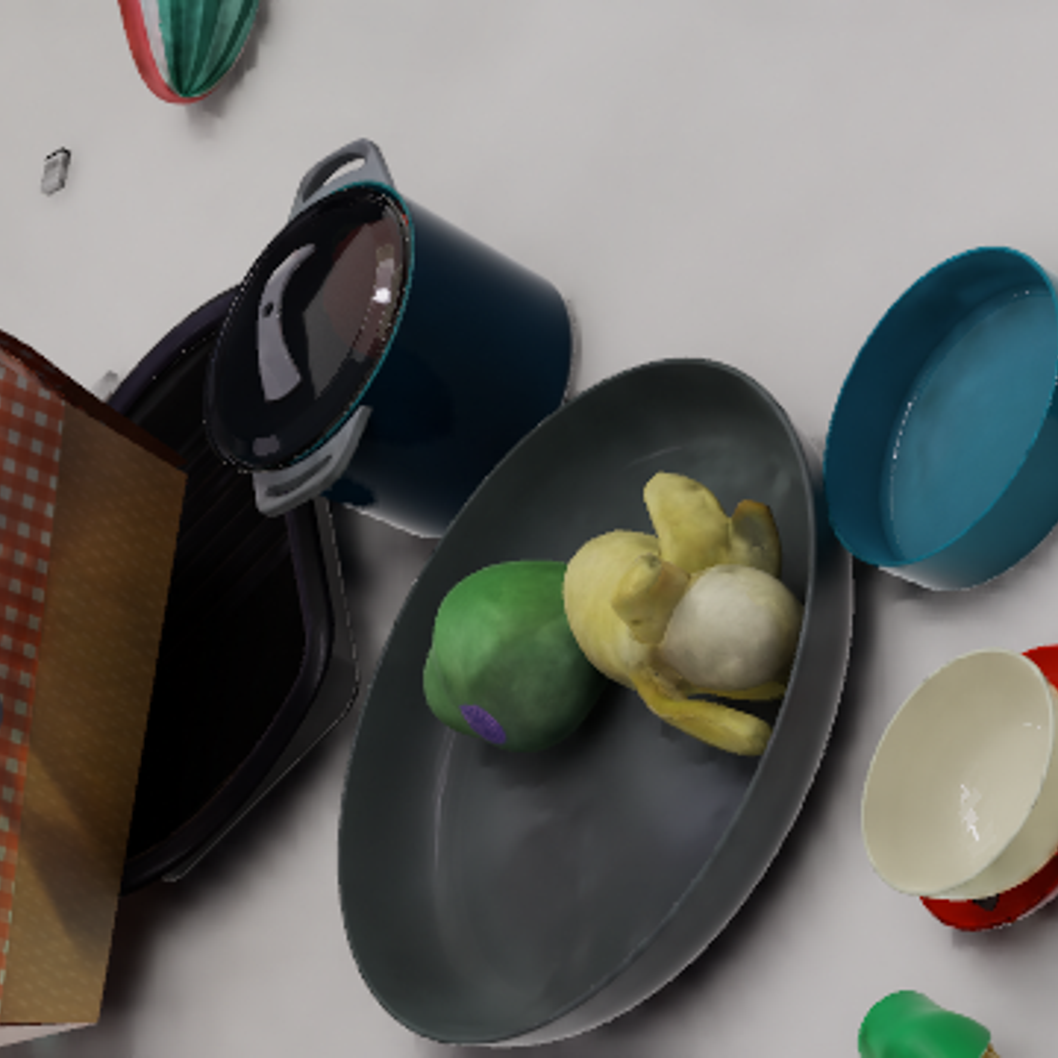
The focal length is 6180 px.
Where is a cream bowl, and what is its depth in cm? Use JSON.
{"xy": [980, 803], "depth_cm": 192.0}
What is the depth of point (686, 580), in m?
2.012
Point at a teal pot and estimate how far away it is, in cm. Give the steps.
Location: (468, 398)
Edge pixels: (398, 528), (440, 217)
Apparent size = √((440 - 398)² + (528 - 217)²) = 314 px
Physical size ≈ 11.6 cm
Depth = focal length · physical size / apparent size = 6180 · 11.6 / 314 = 228.3 cm
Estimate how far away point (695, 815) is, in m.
2.059
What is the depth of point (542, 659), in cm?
209.4
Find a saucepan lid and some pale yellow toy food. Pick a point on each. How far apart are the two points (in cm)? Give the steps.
Saucepan lid: at (324, 277), depth ≈ 222.5 cm
Pale yellow toy food: at (706, 562), depth ≈ 204.1 cm
Offset across the image ≈ 16.6 cm
Depth offset = 222.5 - 204.1 = 18.4 cm
Total distance = √(offset across the image² + depth offset²) = √(16.6² + 18.4²) = 24.8 cm
